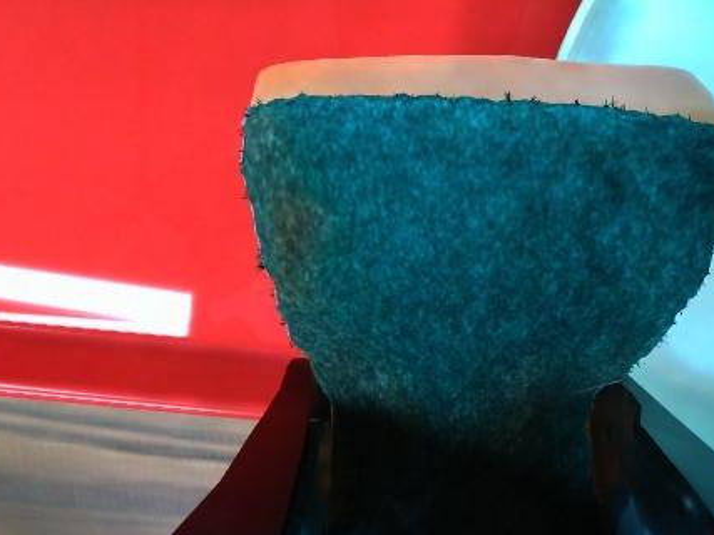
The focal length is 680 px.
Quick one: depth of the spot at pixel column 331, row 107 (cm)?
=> 7.2 centimeters.
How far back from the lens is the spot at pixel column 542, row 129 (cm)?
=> 6.9 centimeters.
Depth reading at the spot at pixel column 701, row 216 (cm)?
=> 7.2 centimeters.
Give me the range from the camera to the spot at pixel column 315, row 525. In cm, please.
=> 7.6 centimeters.
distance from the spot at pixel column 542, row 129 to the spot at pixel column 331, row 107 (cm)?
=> 2.2 centimeters.
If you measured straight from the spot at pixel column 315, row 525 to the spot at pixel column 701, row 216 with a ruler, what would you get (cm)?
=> 5.4 centimeters.
